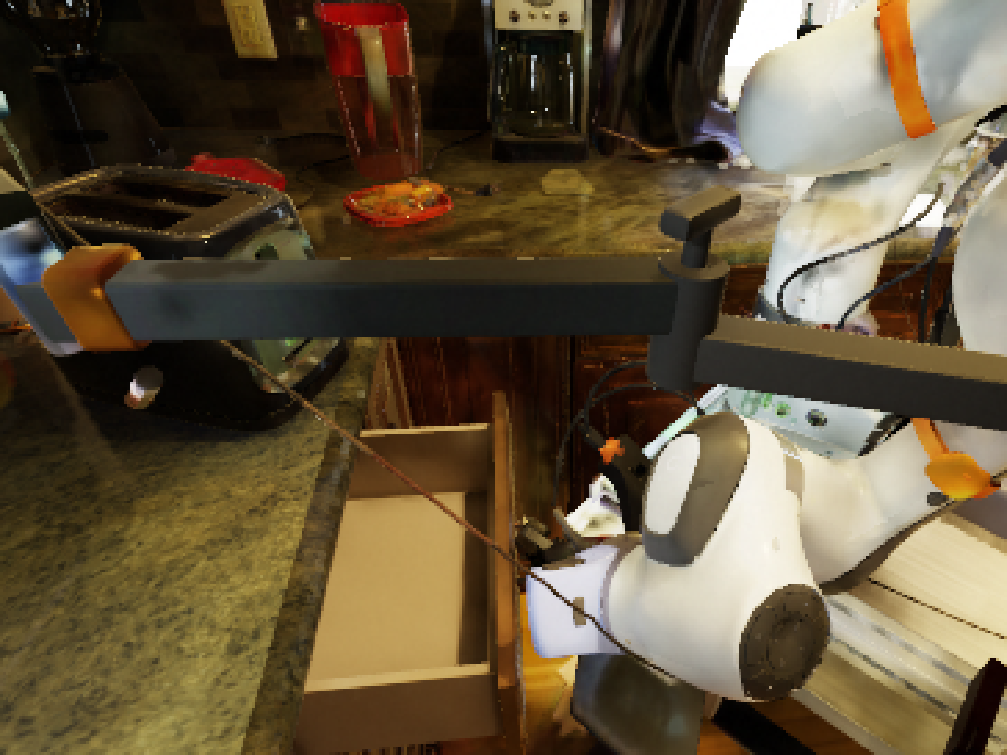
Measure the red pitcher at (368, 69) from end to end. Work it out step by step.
Real size ≈ 31.0 cm
Opposite edges: (359, 0), (384, 179)
Size in the image = sqrt((384 - 359)^2 + (179 - 0)^2) = 181 px
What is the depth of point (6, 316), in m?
0.698
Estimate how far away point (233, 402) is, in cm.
55.6
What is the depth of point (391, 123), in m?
1.005
